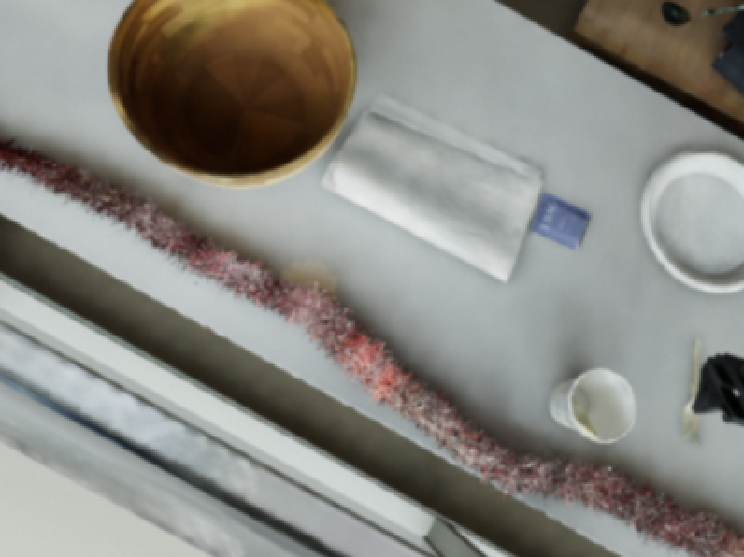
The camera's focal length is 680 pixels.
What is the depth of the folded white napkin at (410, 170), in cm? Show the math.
Real size ≈ 29.1 cm
Endpoints: (347, 138), (526, 228)
Apparent size = √((526 − 347)² + (228 − 138)²) = 200 px
Distance from the camera = focal length × real size ÷ apparent size = 680 × 29.1 ÷ 200 = 98.9 cm
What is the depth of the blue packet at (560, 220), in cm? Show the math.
Real size ≈ 7.7 cm
Endpoints: (536, 210), (584, 231)
Apparent size = √((584 − 536)² + (231 − 210)²) = 52 px
Distance from the camera = focal length × real size ÷ apparent size = 680 × 7.7 ÷ 52 = 100.7 cm
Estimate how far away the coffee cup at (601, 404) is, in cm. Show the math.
Real size ≈ 10.4 cm
Endpoints: (561, 383), (633, 422)
Apparent size = √((633 − 561)² + (422 − 383)²) = 82 px
Distance from the camera = focal length × real size ÷ apparent size = 680 × 10.4 ÷ 82 = 86.2 cm
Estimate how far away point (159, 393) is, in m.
1.593
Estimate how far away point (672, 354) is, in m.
0.996
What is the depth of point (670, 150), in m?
1.075
